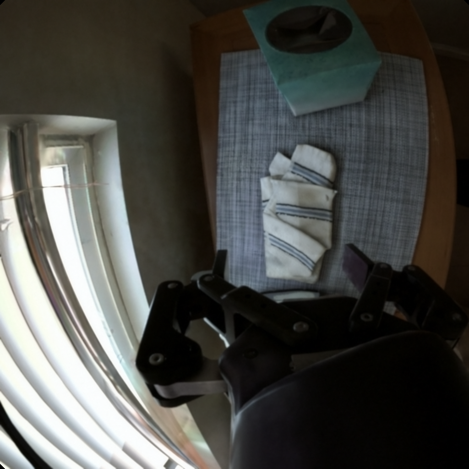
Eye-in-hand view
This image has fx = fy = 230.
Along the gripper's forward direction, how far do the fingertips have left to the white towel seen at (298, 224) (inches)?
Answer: Close to 6 in.
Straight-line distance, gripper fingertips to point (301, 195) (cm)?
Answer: The fingertips are 17 cm from point (301, 195).
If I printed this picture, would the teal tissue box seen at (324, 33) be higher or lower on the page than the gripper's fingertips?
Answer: In the picture, the teal tissue box seen at (324, 33) appears higher than the gripper's fingertips.
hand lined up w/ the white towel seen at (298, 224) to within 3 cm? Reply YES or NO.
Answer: NO
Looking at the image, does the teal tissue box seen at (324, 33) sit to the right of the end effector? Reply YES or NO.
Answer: YES
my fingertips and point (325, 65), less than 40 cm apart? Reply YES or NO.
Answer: YES
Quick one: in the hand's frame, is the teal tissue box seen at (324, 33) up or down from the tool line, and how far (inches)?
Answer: You'd move 8 in up.
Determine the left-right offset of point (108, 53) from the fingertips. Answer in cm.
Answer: 24 cm left or so.
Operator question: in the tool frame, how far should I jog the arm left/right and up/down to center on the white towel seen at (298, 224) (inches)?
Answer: It's 2 in right and 1 in down in the gripper's frame.
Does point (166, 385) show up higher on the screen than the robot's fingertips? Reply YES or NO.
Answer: NO.
